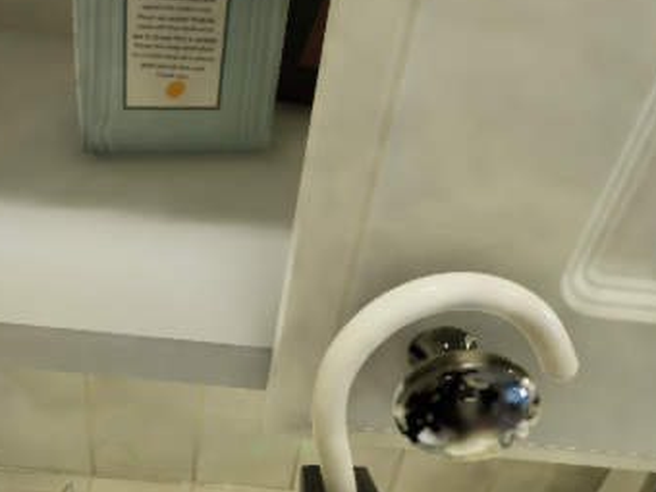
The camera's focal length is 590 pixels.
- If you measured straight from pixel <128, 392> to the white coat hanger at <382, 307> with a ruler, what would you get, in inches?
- About 20.6 in apart.
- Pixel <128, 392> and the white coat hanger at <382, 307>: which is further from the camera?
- Pixel <128, 392>, by depth.
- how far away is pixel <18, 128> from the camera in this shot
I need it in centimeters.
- Its depth is about 26.3 cm.
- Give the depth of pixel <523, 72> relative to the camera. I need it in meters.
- Maybe 0.112 m.
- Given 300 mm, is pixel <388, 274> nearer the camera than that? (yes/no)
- yes
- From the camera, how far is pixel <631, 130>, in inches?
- I'd estimate 4.7 in.
